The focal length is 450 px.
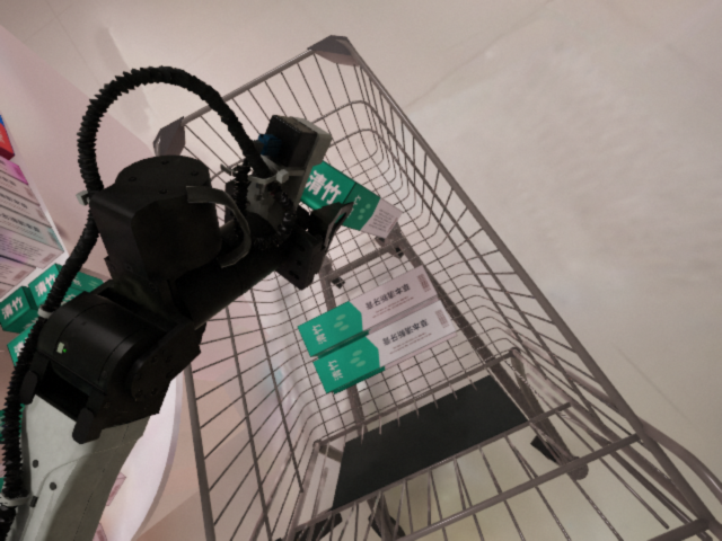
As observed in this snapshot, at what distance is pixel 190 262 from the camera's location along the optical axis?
307 mm

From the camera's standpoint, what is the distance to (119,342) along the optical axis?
0.278 metres

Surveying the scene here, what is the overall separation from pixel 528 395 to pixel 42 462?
818mm

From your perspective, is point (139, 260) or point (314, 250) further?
point (314, 250)

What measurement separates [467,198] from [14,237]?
0.635 meters

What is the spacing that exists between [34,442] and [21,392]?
3.2 centimetres

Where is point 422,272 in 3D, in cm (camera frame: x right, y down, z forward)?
(9.5, 0.3, 70.0)

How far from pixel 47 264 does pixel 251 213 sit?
52.9 cm

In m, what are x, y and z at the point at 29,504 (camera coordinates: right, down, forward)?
(-0.204, 0.144, 0.281)

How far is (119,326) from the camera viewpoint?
287 mm

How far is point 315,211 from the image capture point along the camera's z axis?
0.395 meters

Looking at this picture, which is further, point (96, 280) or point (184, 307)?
point (96, 280)

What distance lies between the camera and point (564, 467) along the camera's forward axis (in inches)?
14.52

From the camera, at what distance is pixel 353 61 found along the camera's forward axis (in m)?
0.618

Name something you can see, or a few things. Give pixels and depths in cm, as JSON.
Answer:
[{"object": "grey metal shopping cart", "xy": [450, 438], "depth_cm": 57.8}, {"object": "box", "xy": [364, 317], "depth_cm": 70.4}, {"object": "carton", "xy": [36, 241], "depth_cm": 68.0}]

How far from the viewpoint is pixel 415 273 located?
70.2cm

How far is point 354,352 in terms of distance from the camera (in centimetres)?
69.8

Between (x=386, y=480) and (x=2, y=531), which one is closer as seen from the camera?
(x=2, y=531)
